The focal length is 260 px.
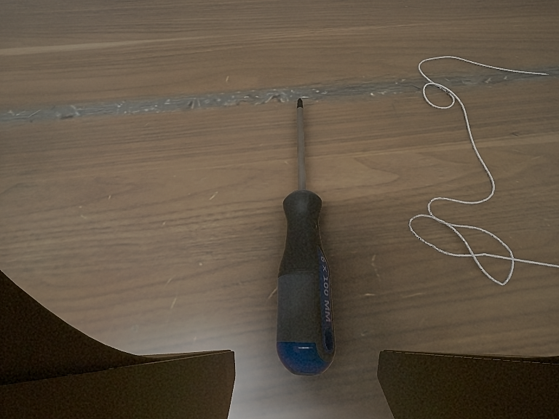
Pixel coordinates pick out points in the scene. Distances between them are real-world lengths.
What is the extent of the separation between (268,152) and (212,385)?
18.8 cm

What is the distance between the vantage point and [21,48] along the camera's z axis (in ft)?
0.949

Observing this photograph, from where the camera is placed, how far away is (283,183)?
21.7 centimetres

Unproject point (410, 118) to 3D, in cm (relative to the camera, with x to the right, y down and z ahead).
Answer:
(12.1, -8.5, 24.6)

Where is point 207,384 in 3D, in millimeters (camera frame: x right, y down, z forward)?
(-17, 42, 63)

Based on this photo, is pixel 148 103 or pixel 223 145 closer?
pixel 223 145

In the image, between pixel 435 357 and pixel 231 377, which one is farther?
pixel 231 377

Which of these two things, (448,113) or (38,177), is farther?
(448,113)

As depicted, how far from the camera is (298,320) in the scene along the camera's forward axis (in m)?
0.142

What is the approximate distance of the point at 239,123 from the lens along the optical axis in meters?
0.244

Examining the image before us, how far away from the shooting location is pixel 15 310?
20 mm

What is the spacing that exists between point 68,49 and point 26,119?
0.099 metres

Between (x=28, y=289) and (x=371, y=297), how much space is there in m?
0.236

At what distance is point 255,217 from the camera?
20.4 centimetres

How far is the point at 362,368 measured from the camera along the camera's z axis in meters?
0.162

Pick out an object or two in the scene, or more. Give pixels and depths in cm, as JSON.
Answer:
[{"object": "white string", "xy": [445, 198], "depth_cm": 20.8}]

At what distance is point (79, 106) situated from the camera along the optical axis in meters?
0.253

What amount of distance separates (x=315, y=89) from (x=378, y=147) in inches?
3.42
